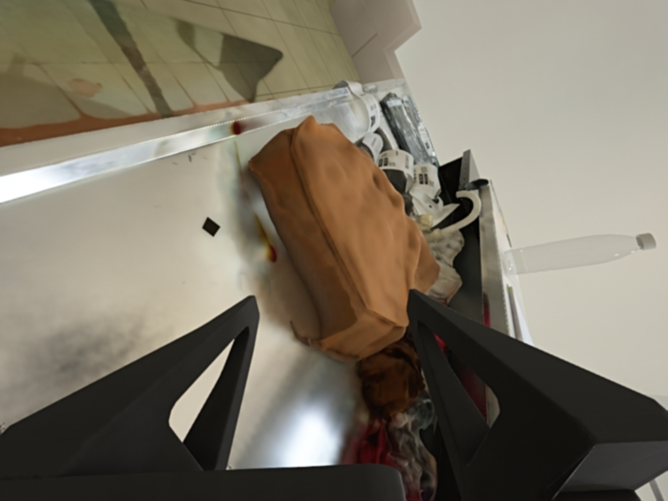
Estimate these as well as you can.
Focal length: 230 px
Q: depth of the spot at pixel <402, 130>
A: The depth is 90.7 centimetres.
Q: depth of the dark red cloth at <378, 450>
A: The depth is 36.6 centimetres.
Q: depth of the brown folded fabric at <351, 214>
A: The depth is 31.3 centimetres.
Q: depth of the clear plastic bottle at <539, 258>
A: The depth is 49.5 centimetres.
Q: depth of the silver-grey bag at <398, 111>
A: The depth is 92.4 centimetres.
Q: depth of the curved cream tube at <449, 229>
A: The depth is 65.8 centimetres.
